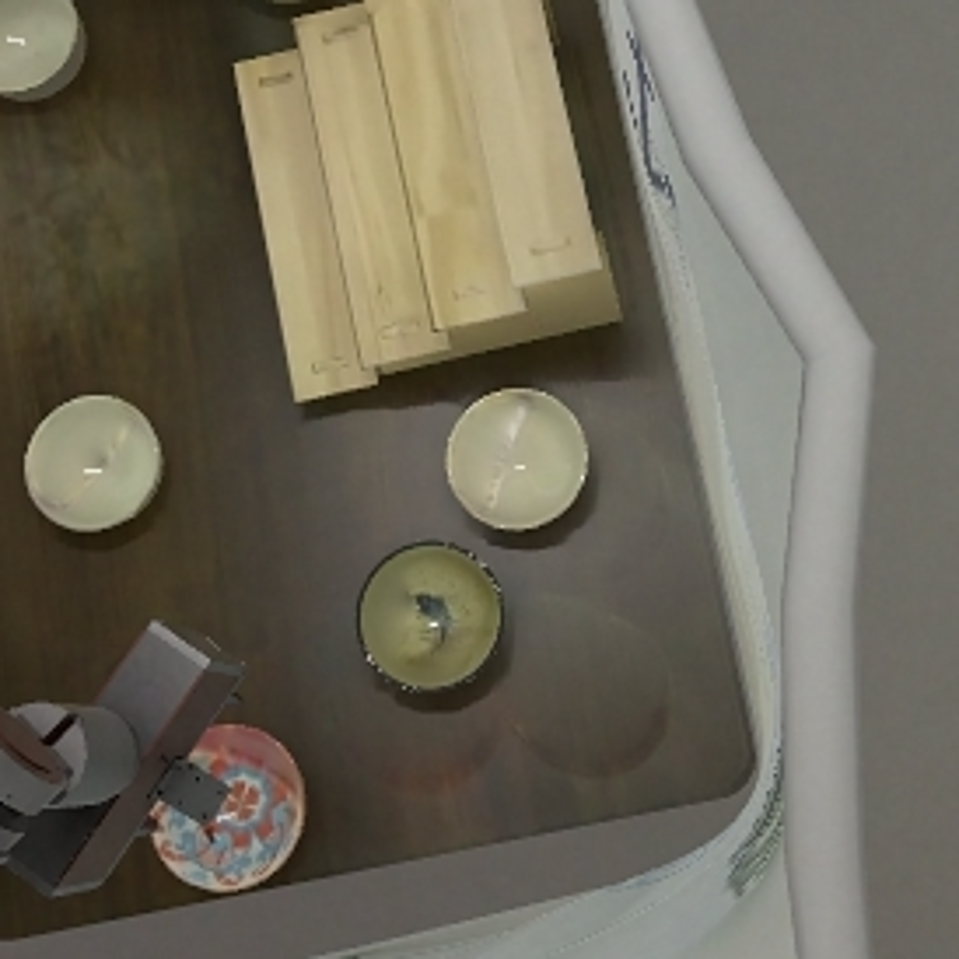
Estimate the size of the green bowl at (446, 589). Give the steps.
True size ≈ 11.6 cm
Edge pixels: (430, 539), (430, 692)
Size in the image = 692 - 539 = 153 px
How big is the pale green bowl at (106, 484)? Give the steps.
True size ≈ 10.5 cm
Edge pixels: (24, 463), (161, 463)
Size in the image = 161 - 24 = 137 px
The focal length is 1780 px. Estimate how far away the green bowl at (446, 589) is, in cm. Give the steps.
Distance = focal length · true size / size in the image = 1780 · 11.6 / 153 = 135.0 cm
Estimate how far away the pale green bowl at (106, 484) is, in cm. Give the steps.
Distance = focal length · true size / size in the image = 1780 · 10.5 / 137 = 136.4 cm
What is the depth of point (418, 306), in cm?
135.7
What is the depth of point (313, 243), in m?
1.44
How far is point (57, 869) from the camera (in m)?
0.98
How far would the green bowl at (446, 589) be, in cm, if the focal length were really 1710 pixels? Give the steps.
Distance = focal length · true size / size in the image = 1710 · 11.6 / 153 = 129.6 cm
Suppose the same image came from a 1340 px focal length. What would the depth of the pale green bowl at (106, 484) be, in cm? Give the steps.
Distance = focal length · true size / size in the image = 1340 · 10.5 / 137 = 102.7 cm
